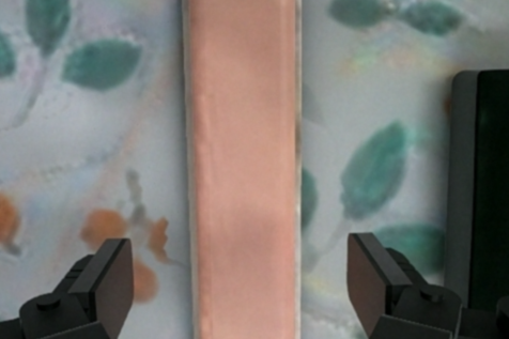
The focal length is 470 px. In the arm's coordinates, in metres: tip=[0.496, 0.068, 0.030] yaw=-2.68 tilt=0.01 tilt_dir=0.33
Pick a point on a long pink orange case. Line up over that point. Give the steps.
Long pink orange case: at (261, 306)
Where the gripper would land: (239, 213)
Error right in the image ≈ 0.009 m
Error up in the image ≈ -0.042 m
Image right, in the arm's axes = (cos(yaw), sin(yaw)) = (cos(-2.68), sin(-2.68)) = (-0.895, -0.445)
Image up, in the arm's axes = (-sin(yaw), cos(yaw)) = (0.445, -0.895)
Move = error right × image right + error up × image up = 0.009 × (-0.895, -0.445) + (-0.042) × (0.445, -0.895) = (-0.027, 0.034) m
Target = tip + move = (0.496, 0.068) + (-0.027, 0.034) = (0.469, 0.102) m
Distance to move = √((-0.027)² + 0.034²) = 0.043 m
Lined up before moving (within 0.02 m)? 0.043 ≥ 0.02, so no
